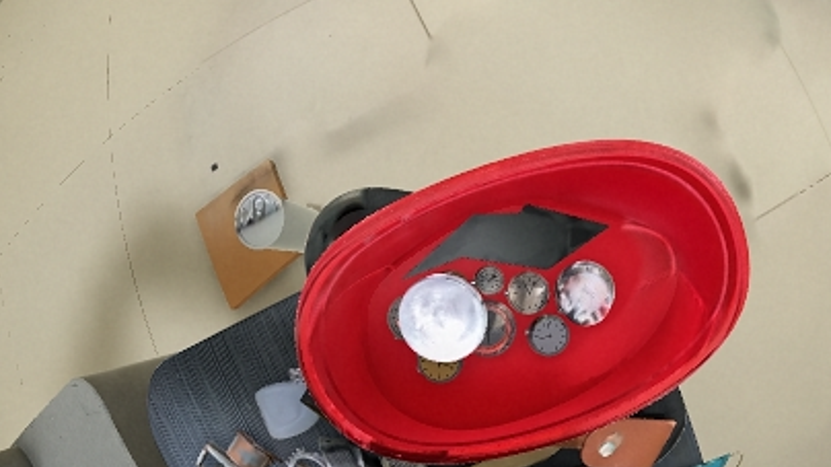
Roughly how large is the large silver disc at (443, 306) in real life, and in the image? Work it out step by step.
True size ≈ 4.5 cm
Edge pixels: (443, 274), (443, 361)
Size in the image = 361 − 274 = 87 px
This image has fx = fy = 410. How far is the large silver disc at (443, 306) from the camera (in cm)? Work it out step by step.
Distance = focal length × true size ÷ size in the image = 410 × 4.5 ÷ 87 = 21.2 cm
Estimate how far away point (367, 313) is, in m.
0.22
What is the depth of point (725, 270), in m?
0.18
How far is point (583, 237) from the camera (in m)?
0.23
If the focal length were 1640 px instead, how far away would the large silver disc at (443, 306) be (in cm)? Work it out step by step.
Distance = focal length × true size ÷ size in the image = 1640 × 4.5 ÷ 87 = 84.8 cm
